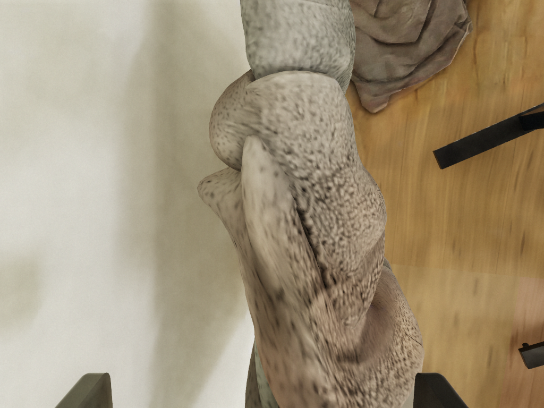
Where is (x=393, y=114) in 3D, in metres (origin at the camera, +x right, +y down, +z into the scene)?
(0.432, -0.319, 1.173)

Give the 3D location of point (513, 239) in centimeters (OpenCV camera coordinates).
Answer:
(85.1, 12.4, 116.0)

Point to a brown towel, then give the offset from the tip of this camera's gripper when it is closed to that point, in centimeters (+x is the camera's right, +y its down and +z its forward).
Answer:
[342,336], offset (2.9, -0.4, 2.1)

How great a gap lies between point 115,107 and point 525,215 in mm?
1380

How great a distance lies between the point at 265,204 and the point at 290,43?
0.201 feet

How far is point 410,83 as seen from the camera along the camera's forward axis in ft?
3.565

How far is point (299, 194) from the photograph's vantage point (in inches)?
4.86

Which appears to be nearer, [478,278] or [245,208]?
[245,208]

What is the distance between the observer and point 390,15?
105.8 cm

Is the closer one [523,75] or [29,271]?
[29,271]

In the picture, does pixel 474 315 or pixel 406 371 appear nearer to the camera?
pixel 406 371

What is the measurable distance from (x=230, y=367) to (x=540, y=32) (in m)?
1.366

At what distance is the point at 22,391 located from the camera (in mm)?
111

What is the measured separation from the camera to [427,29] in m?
1.046

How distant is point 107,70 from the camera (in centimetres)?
14.1

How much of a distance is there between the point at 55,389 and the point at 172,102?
6.05 inches

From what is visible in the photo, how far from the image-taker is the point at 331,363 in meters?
0.111

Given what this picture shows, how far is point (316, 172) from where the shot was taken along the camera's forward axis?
0.412 feet
